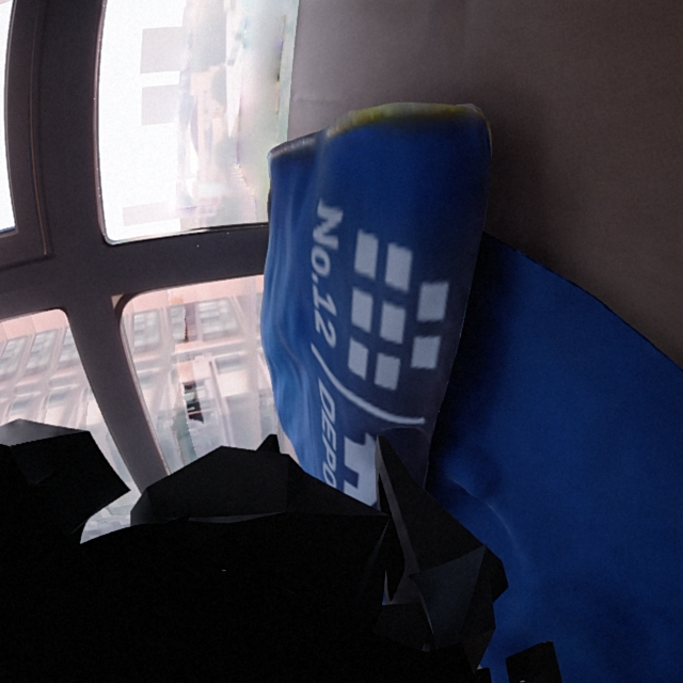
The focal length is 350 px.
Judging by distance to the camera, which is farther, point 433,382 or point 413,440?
point 413,440

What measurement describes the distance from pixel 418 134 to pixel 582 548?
0.219m

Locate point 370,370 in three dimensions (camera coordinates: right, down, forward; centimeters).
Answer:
(1.6, 1.6, 18.9)

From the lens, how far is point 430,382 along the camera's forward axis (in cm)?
17.9

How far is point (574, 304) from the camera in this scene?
12.3 cm

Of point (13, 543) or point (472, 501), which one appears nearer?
point (13, 543)

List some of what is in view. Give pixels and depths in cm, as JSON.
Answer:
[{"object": "folded blue shirt", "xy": [395, 232], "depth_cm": 15.9}]

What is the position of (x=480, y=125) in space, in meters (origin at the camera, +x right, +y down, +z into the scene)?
(0.065, -0.101, 0.136)

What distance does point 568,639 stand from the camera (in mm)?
125

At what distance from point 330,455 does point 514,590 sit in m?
0.166

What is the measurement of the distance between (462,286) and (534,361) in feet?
0.157

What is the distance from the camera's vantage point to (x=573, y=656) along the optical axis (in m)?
0.120

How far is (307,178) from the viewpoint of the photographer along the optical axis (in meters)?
0.234

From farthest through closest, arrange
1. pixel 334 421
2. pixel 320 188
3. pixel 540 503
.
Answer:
pixel 334 421
pixel 320 188
pixel 540 503

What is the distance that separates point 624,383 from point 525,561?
12.5cm

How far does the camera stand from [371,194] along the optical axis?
0.557 ft

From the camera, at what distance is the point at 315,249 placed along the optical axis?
0.199 metres

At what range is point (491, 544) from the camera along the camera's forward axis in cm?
19.8
